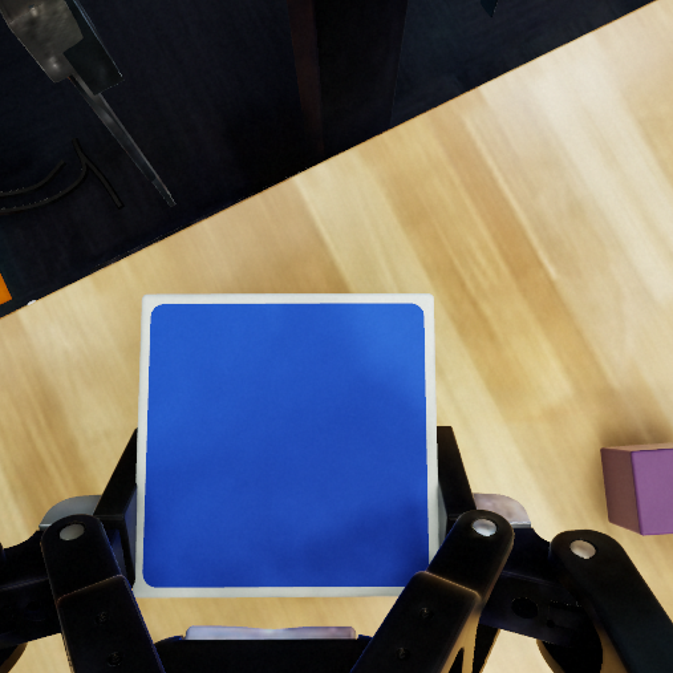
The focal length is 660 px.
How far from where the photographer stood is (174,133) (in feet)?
3.27

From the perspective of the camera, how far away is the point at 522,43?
100.9 centimetres

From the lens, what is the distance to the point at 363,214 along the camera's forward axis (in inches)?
9.25

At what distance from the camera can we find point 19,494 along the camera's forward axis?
224 millimetres

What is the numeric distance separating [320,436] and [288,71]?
959 millimetres

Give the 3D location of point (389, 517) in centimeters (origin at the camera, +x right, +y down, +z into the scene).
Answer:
(1.2, 4.2, 15.2)

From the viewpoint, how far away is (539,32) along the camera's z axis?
101.1cm

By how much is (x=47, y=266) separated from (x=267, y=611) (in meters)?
0.88

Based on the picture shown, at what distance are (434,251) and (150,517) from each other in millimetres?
134

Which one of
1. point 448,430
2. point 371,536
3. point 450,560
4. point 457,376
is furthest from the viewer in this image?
point 457,376

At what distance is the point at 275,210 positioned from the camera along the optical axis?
23.6 centimetres

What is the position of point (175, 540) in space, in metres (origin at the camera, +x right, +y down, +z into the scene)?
(-0.037, 0.047, 0.151)

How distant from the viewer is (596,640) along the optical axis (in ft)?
0.44

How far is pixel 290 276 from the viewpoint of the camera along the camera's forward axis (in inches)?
9.15

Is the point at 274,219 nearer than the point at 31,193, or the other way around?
the point at 274,219

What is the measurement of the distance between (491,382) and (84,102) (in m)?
0.97

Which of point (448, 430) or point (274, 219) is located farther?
point (274, 219)
